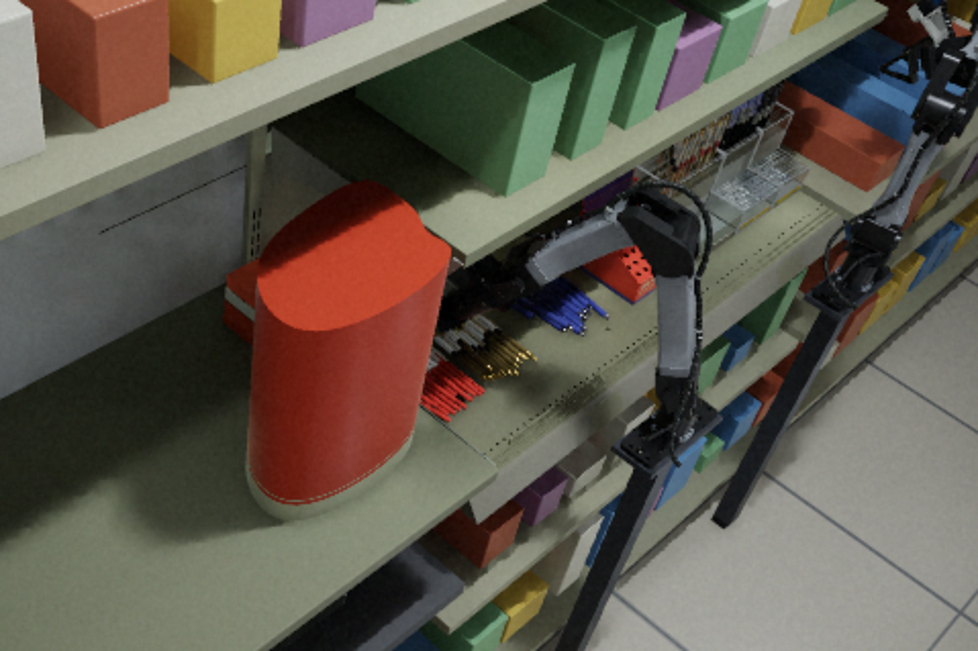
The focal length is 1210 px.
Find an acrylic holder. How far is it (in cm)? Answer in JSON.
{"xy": [756, 198], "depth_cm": 251.2}
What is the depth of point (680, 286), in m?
1.792
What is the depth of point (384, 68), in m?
1.245
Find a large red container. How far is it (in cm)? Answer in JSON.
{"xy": [341, 286], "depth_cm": 146.5}
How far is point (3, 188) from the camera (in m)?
1.012
